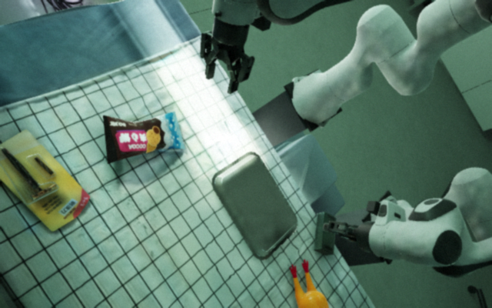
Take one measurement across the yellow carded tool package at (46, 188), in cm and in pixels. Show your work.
True size ≈ 19.0 cm
Endpoints: (2, 143), (75, 217)
Apparent size = sqrt((75 - 2)^2 + (217 - 143)^2) = 104 px
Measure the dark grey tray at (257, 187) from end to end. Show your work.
True size ≈ 25.5 cm
Endpoints: (230, 163), (281, 245)
Apparent size = sqrt((281 - 230)^2 + (245 - 163)^2) = 97 px
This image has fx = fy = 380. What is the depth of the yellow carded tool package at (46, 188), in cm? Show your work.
Distance = focal length * true size / apparent size = 380 * 19.0 / 104 = 69.4 cm
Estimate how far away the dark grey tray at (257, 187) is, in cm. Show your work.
Distance = focal length * true size / apparent size = 380 * 25.5 / 97 = 99.9 cm
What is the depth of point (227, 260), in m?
0.90
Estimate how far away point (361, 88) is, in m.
1.08
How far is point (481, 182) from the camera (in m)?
0.98
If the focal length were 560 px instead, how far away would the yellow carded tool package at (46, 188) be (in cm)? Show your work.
Distance = focal length * true size / apparent size = 560 * 19.0 / 104 = 102.3 cm
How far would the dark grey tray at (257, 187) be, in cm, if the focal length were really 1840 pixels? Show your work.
Distance = focal length * true size / apparent size = 1840 * 25.5 / 97 = 483.7 cm
